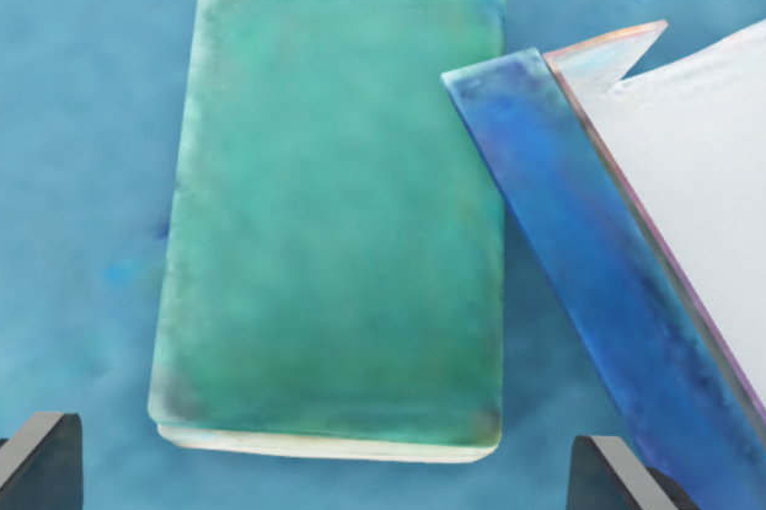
What is the current distance between the fingertips and the spot at pixel column 352, row 300 (m)? Number only.
0.036

In the wrist-mounted camera's frame, is an up or a down shift needed to point at the spot at pixel column 225, row 123?
up

What's the forward offset of the spot at pixel column 225, row 123 from the fingertips along the tool axis (m)? Number only.
0.048

For the next grasp on the spot at pixel column 207, row 388, shift left or shift right?
left

Relative to the gripper, how far over to the left or right is the spot at pixel column 225, row 123 (m)?
left: 0.023

How far does the arm still need to advance before the fingertips are even with the spot at pixel column 207, row 388 (m)? Number only.
0.018

